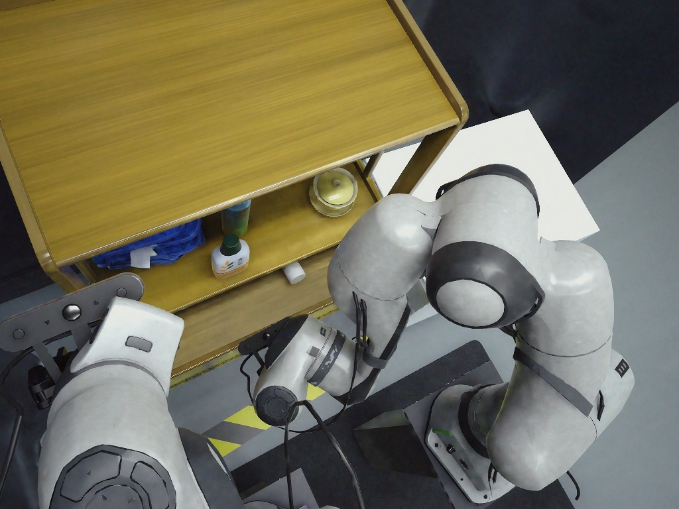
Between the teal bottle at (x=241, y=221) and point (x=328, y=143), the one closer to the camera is point (x=328, y=143).
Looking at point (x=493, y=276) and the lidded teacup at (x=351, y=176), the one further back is the lidded teacup at (x=351, y=176).
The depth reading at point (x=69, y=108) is 700 millimetres.
